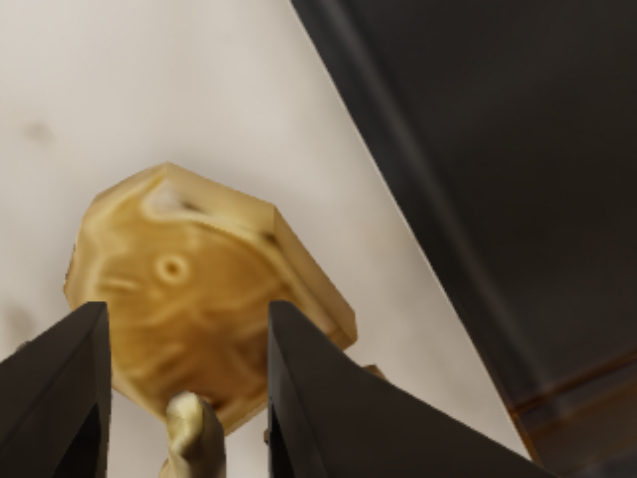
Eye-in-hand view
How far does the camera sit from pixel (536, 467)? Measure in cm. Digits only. 9.6
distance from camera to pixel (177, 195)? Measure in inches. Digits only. 6.6
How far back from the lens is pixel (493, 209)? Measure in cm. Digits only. 16.9
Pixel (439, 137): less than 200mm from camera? Yes.
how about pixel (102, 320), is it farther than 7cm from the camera Yes.
